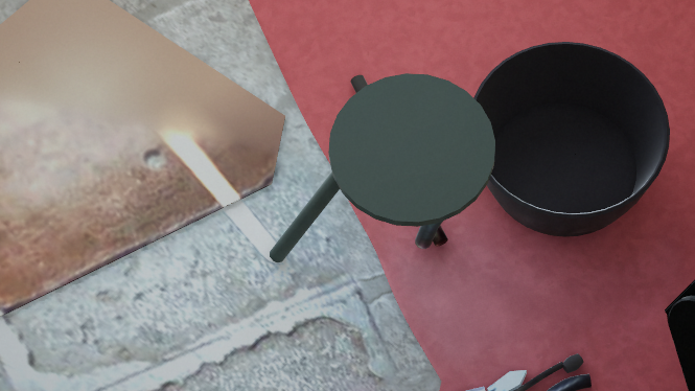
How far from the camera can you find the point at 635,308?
462.9 cm

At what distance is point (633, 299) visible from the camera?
463.6 centimetres

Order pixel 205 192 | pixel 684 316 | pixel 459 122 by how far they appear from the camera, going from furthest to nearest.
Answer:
pixel 205 192 → pixel 459 122 → pixel 684 316

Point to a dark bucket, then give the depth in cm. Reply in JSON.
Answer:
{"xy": [566, 151], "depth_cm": 475.6}

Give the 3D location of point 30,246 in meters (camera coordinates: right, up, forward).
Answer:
(-0.526, -0.084, 4.705)

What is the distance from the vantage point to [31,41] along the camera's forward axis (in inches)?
192.23

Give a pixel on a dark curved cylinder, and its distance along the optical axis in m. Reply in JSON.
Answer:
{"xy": [569, 385], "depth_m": 4.545}

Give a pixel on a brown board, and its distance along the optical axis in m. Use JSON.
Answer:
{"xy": [119, 136], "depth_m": 4.794}

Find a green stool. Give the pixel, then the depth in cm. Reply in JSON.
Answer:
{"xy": [380, 165], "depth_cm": 438.2}

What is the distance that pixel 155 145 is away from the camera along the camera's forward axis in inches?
188.37

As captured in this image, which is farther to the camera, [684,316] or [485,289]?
[485,289]

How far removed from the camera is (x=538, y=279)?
465.7 centimetres

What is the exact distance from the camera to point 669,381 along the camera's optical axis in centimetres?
457.0

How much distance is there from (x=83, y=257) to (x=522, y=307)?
73.1 centimetres

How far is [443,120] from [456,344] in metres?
0.41

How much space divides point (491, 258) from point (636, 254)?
240mm

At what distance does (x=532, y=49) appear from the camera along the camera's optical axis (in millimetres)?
4705

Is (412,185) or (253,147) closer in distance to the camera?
(412,185)

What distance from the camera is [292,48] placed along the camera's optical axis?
4866 millimetres

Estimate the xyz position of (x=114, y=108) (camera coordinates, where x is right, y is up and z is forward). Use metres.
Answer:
(-0.397, 0.149, 4.819)

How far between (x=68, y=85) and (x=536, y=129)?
0.80 m
